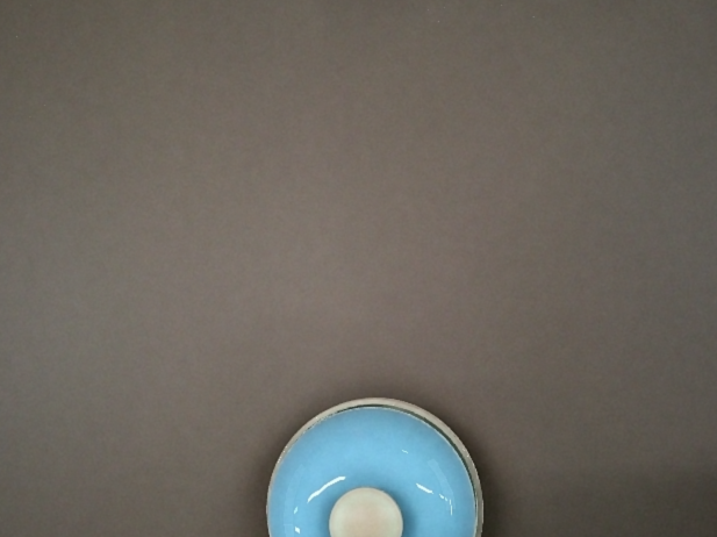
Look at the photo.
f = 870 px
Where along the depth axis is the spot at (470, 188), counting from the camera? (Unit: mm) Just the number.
285

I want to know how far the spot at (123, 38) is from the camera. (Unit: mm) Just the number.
303

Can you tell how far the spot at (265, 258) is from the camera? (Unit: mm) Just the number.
286

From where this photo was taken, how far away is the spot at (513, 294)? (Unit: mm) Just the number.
278

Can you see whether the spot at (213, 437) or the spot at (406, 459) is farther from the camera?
spot at (213, 437)

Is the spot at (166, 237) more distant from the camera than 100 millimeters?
yes

